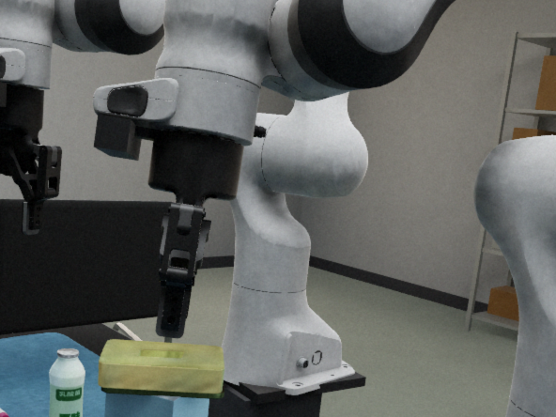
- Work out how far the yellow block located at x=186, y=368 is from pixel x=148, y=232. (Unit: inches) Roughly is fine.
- approximately 46 inches
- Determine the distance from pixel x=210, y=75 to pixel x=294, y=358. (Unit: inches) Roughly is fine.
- approximately 22 inches
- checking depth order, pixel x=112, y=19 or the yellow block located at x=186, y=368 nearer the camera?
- the yellow block located at x=186, y=368
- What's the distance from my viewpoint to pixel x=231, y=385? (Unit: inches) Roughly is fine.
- approximately 40 inches
